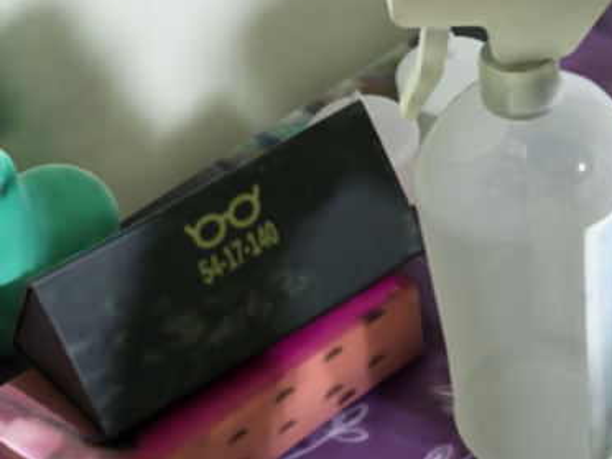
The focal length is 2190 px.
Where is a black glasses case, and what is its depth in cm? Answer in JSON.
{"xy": [106, 336], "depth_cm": 87.1}
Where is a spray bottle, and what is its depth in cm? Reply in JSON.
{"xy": [545, 222], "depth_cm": 79.6}
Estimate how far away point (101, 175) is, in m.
1.059
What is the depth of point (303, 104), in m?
1.140
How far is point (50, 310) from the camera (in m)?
0.860
